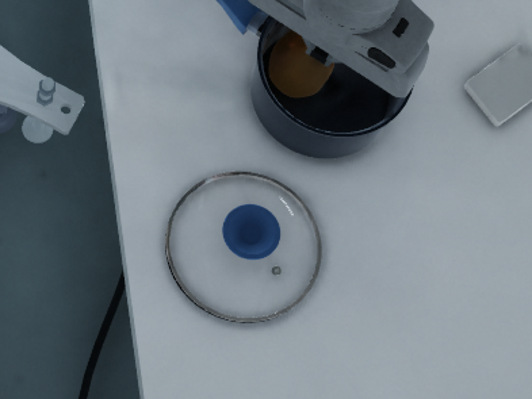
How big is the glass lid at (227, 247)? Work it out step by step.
Actual size ~ 16.7 cm
Edge pixels: (165, 247), (322, 247)
Size in pixels = 322 - 165 = 157 px
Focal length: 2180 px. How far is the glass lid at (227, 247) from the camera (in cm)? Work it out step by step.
Depth = focal length * actual size / size in pixels = 2180 * 16.7 / 157 = 231.9 cm
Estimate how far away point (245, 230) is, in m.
2.264
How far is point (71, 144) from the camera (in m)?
3.117
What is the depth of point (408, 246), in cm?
234.3
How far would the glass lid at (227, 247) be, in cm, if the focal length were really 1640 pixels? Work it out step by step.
Depth = focal length * actual size / size in pixels = 1640 * 16.7 / 157 = 174.4 cm
